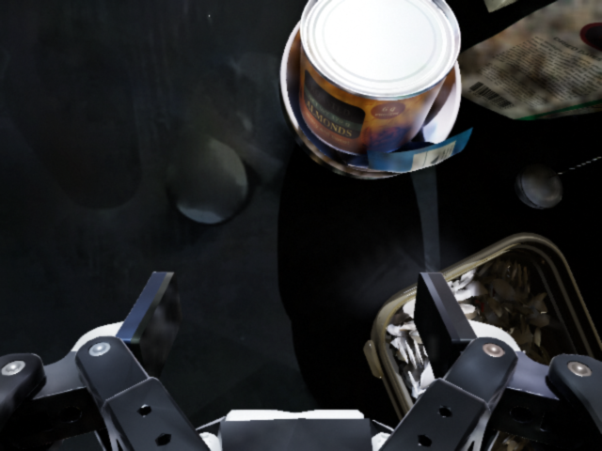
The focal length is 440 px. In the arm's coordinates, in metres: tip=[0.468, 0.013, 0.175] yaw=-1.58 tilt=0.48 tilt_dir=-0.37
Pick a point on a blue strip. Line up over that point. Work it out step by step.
Blue strip: at (388, 161)
Going straight down, the gripper lands at: (262, 255)
Error right in the image ≈ 0.065 m
Error up in the image ≈ 0.058 m
Image right, in the arm's axes = (cos(yaw), sin(yaw)) = (cos(-1.58), sin(-1.58)) = (-0.009, -1.000)
Image up, in the arm's axes = (-sin(yaw), cos(yaw)) = (1.000, -0.009)
Move = error right × image right + error up × image up = 0.065 × (-0.009, -1.000) + 0.058 × (1.000, -0.009) = (0.057, -0.066) m
Goal = tip + move = (0.468, 0.013) + (0.057, -0.066) = (0.525, -0.053) m
Length of the move = √(0.057² + (-0.066)²) = 0.087 m
Lined up to begin with (within 0.02 m)? 0.087 ≥ 0.02, so no
